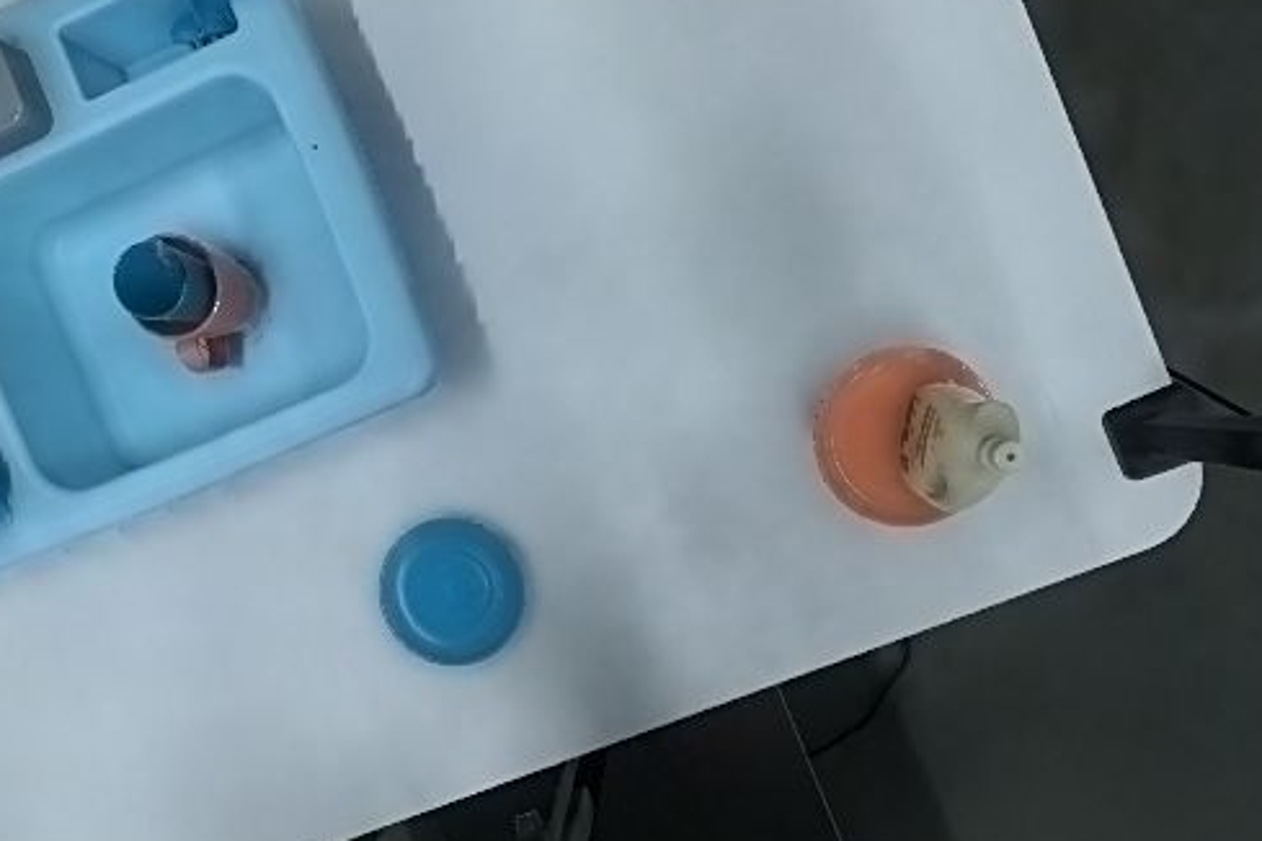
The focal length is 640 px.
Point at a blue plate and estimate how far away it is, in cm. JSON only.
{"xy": [458, 615], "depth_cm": 42.7}
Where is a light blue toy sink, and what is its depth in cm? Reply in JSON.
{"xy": [32, 210], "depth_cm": 36.8}
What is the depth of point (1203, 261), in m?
1.002
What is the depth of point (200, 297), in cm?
34.8
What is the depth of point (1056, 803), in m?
1.061
